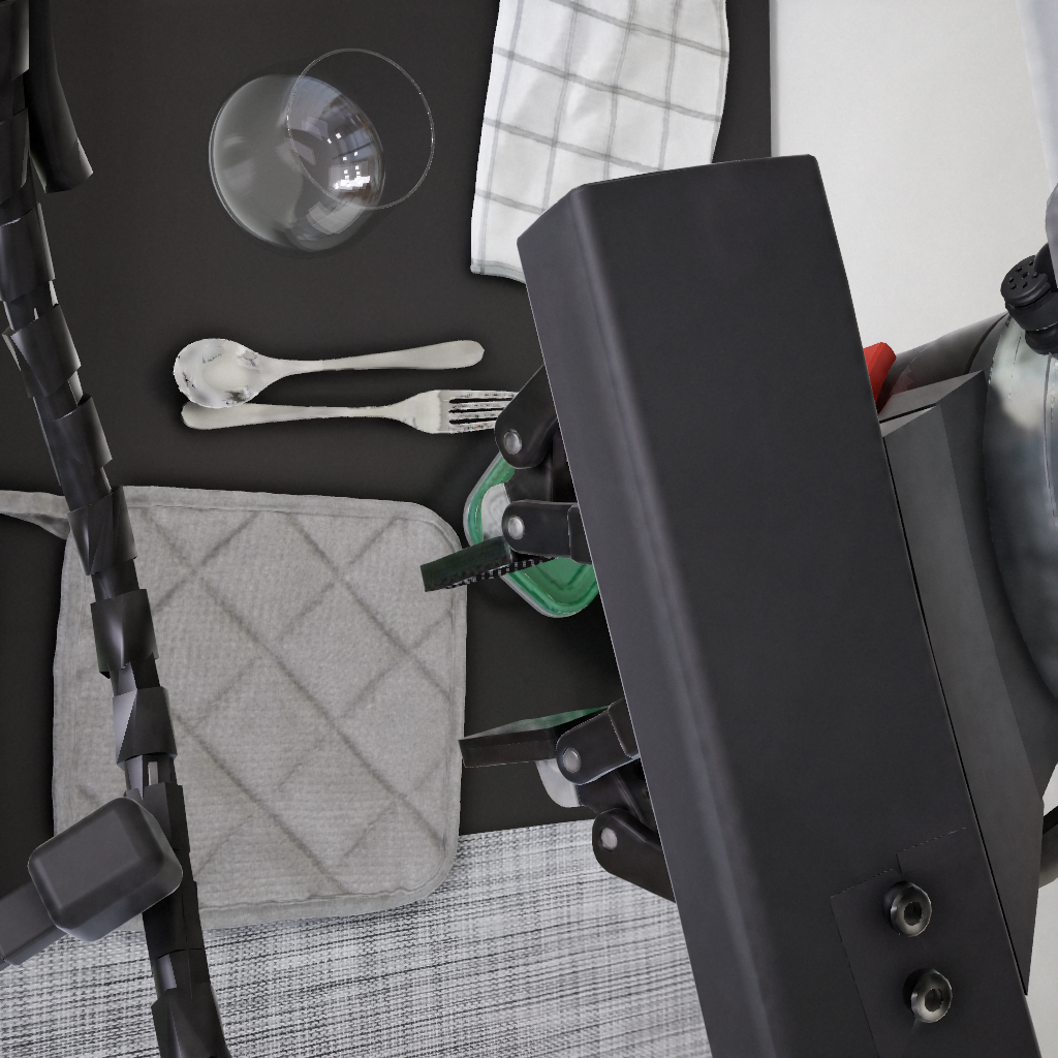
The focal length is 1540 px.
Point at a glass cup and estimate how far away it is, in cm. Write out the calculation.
Position in the image: (301, 193)
Opposite edges: (209, 183), (433, 127)
Apparent size = sqrt((433 - 209)^2 + (183 - 127)^2) = 231 px
Physical size: about 10.6 cm
Distance from the camera = focal length * physical size / apparent size = 1540 * 10.6 / 231 = 70.7 cm
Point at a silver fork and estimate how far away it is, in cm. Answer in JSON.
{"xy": [436, 407], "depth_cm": 80.1}
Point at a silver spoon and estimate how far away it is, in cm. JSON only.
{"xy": [204, 377], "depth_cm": 73.8}
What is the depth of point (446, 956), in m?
0.81
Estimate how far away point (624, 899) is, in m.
0.86
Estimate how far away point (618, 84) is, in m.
0.85
